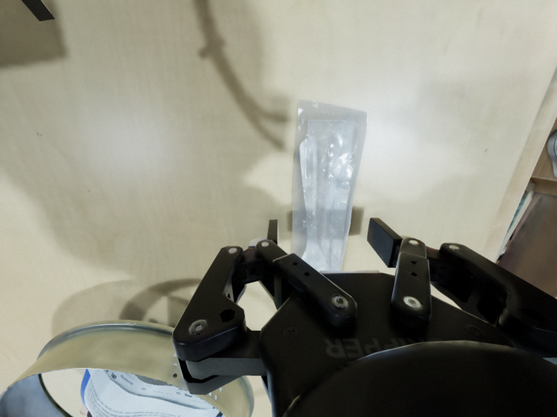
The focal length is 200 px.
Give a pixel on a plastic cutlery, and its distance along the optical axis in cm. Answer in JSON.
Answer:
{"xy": [316, 200], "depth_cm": 16.2}

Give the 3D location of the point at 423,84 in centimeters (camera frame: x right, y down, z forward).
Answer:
(10.4, -8.9, 14.1)

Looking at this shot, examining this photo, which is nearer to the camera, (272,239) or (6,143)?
(272,239)

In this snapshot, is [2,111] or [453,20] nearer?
[453,20]

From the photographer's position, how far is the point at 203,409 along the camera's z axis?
174mm

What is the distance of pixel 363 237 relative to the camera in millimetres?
185

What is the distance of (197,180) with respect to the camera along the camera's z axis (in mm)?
167

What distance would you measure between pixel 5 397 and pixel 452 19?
0.422m

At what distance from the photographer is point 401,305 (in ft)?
0.222

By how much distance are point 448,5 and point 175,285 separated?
31.5 centimetres

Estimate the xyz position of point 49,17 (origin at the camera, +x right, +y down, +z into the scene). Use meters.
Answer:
(-0.096, -0.080, 0.082)

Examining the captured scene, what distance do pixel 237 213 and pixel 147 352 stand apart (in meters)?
0.121

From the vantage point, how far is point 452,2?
125 mm

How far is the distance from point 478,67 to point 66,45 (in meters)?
0.287

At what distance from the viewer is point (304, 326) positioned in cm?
6.9

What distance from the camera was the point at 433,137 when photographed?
153 millimetres

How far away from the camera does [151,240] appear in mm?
189

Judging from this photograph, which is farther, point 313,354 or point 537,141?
point 537,141
